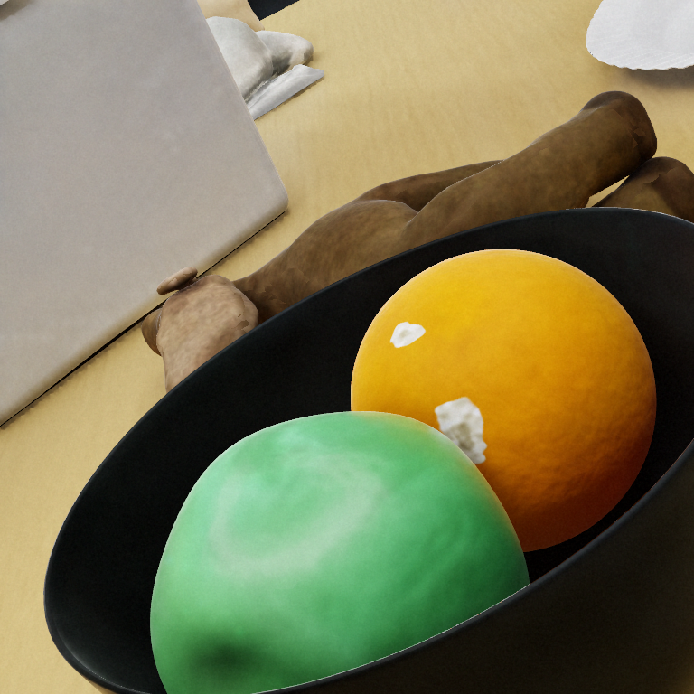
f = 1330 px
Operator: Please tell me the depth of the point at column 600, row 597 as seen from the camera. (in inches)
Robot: 8.9
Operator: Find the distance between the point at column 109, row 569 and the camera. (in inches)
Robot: 12.8
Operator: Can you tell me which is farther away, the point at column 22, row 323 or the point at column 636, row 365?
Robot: point at column 22, row 323
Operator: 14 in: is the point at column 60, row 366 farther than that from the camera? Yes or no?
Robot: Yes
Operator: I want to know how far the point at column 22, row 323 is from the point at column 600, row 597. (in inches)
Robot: 16.4
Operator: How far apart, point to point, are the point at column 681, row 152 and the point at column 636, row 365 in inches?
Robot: 9.2
